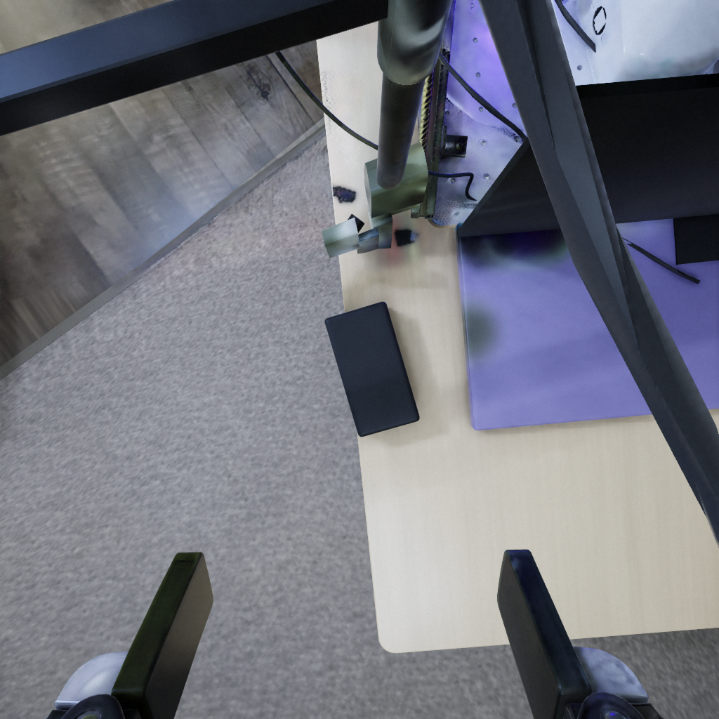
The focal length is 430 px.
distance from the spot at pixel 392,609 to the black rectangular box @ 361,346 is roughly 0.347 m
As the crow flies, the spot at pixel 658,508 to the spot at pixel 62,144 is 1.670 m.
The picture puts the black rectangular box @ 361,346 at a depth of 0.488 m.
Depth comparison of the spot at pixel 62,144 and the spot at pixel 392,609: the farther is the spot at pixel 62,144.
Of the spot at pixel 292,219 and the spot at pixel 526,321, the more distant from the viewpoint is the spot at pixel 292,219.
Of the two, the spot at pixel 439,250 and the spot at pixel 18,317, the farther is the spot at pixel 18,317.
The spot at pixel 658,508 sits 0.535 m from the camera.
